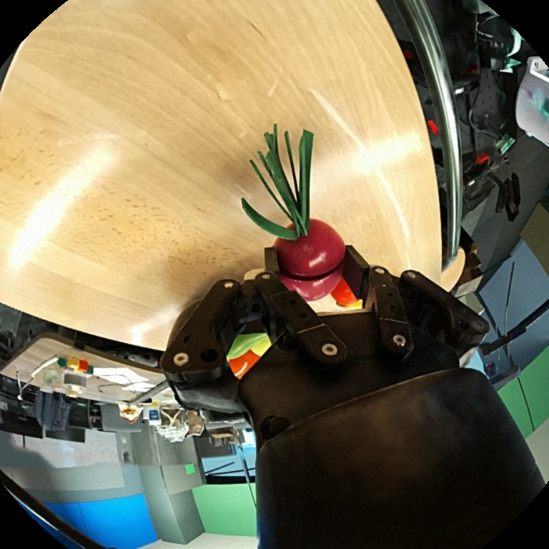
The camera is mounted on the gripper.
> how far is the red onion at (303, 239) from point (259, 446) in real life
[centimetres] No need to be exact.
11
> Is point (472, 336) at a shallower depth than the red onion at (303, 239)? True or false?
true
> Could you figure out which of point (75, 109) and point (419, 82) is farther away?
point (419, 82)
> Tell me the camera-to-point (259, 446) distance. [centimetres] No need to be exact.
5
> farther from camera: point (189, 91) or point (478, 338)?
point (189, 91)
